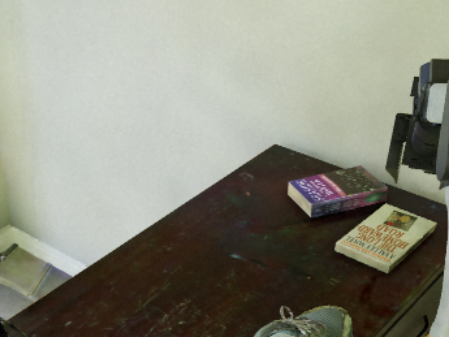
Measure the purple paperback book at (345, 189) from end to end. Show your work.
Real size: about 18.0 cm
Opposite edges: (294, 201), (381, 181)
Apparent size = sqrt((381 - 294)^2 + (201 - 181)^2) = 89 px
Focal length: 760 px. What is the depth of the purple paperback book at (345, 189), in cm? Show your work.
Depth = focal length * real size / apparent size = 760 * 18.0 / 89 = 153.7 cm
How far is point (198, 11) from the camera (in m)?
1.727
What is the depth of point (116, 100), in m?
2.058
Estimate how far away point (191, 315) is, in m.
1.263
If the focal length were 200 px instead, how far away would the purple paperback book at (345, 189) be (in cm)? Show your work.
Depth = focal length * real size / apparent size = 200 * 18.0 / 89 = 40.4 cm
